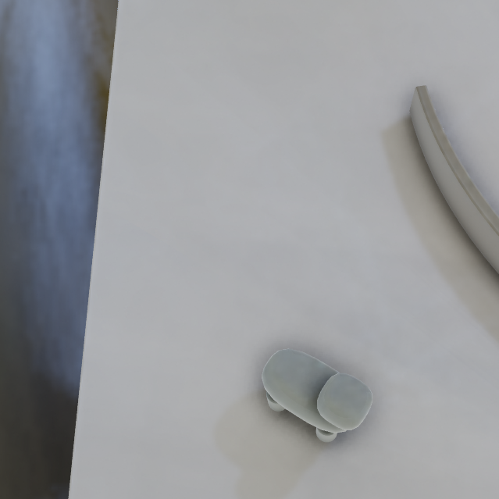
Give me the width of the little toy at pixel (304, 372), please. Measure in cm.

2.2

